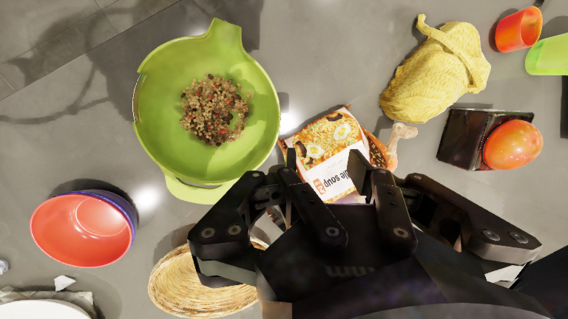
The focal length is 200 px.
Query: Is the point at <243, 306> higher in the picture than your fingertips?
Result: no
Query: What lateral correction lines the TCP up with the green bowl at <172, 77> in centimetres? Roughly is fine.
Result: left 19 cm
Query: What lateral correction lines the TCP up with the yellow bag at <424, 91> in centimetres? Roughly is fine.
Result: right 18 cm
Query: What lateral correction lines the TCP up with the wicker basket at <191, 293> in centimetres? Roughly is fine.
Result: left 22 cm
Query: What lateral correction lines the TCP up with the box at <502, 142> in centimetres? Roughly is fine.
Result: right 32 cm
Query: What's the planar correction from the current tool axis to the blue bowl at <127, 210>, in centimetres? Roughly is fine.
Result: left 30 cm / down 15 cm
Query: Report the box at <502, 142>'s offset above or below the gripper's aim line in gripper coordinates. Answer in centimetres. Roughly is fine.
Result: down 5 cm
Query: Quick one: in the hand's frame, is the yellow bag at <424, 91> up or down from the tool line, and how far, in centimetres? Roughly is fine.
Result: up 3 cm
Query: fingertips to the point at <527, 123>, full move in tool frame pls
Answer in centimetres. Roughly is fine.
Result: right 36 cm / down 2 cm / forward 17 cm
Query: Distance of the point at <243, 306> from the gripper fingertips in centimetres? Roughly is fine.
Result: 39 cm
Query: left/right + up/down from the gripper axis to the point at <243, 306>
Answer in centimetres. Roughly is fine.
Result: left 11 cm / down 36 cm
